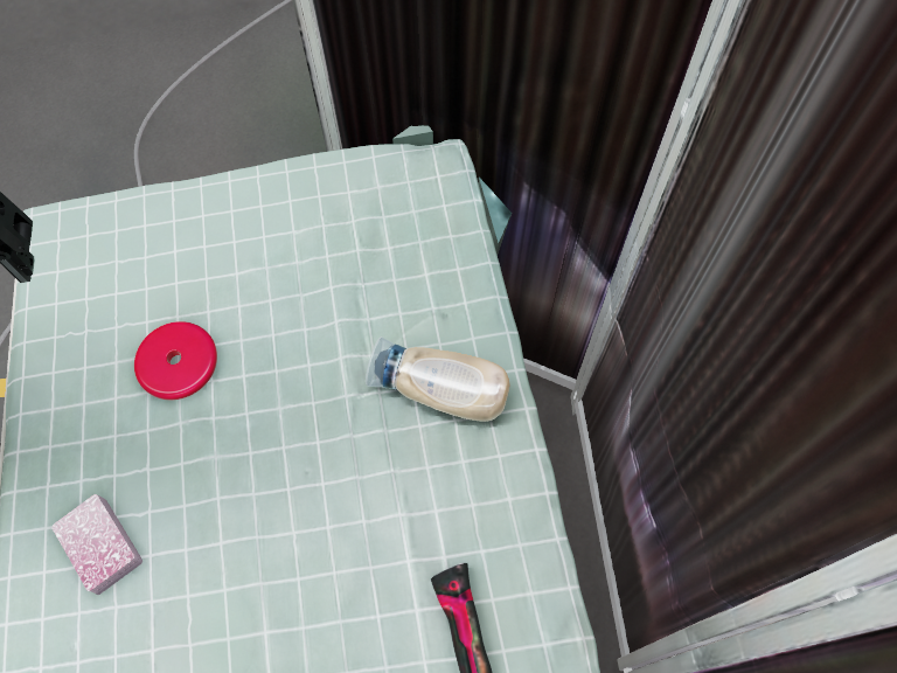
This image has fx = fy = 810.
Grasp planning: width of the beige sauce bottle?
Answer:
Just about 0.064m.
how long is the beige sauce bottle actually, not in the image
Answer:
Best guess, 0.151m.
How much jaw opening does the red round disc require?
Answer:
I'd say 0.099m.
